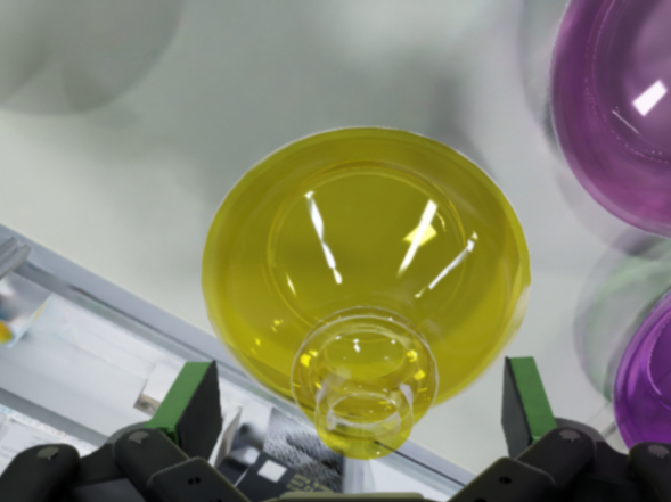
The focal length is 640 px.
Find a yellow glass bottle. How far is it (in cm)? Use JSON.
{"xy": [384, 306], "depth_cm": 23.8}
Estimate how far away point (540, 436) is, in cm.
15.5
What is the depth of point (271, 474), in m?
1.331
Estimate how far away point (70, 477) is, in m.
0.140
